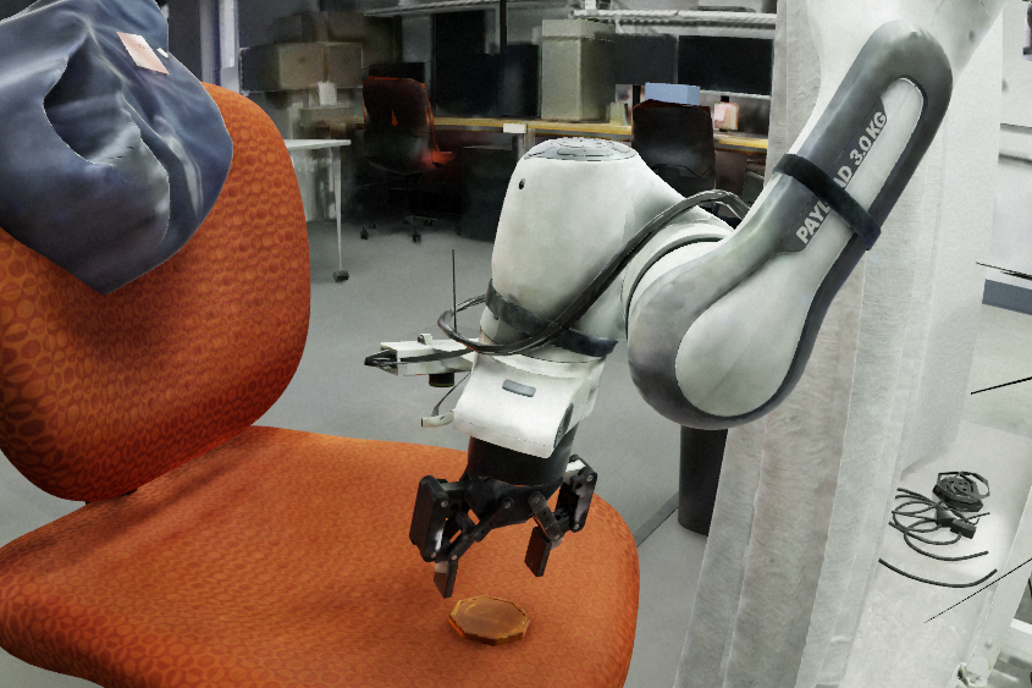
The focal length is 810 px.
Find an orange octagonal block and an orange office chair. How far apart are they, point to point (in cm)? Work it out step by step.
Orange octagonal block: at (487, 626), depth ≈ 64.3 cm
Orange office chair: at (323, 574), depth ≈ 75.2 cm
Gap in the image plane ≈ 15.2 cm
Depth gap = 75.2 − 64.3 = 10.9 cm
Total distance = √(gap in the image plane² + depth gap²) = √(15.2² + 10.9²) = 18.7 cm
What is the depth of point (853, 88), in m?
0.35
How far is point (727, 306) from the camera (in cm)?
38.7
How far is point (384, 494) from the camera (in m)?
0.88
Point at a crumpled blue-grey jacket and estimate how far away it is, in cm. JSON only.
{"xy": [125, 172], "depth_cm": 54.6}
